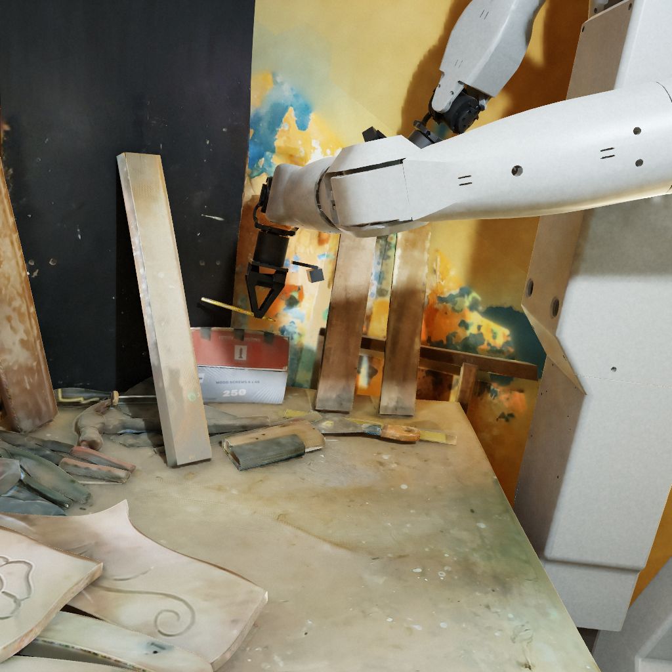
- what's the real distance the long wooden slat at pixel x=183, y=426 to the spot at pixel x=580, y=604
Give it in mm.
= 669
- Please verify whether the lens is less than 1700 mm from the spot at pixel x=92, y=539. (Y/N)
= Y
- Distance of the leaning wooden slat at pixel x=399, y=308 from the lens (mm)?
= 1184
- depth from camera for the sanding block at pixel x=249, y=445
Give it in mm.
= 986
- Less than 400 mm from the camera: is that where the spot at pixel x=75, y=203 is? (Y/N)
= N
- Estimate the true distance between the spot at pixel x=455, y=90 and the sanding block at pixel x=249, y=445. Give it in mm.
= 648
- Say the depth of the long wooden slat at pixel x=183, y=426. Give it in mm.
= 945
- Tell me the distance from the camera to the spot at pixel x=43, y=460. Give it in mm.
= 864
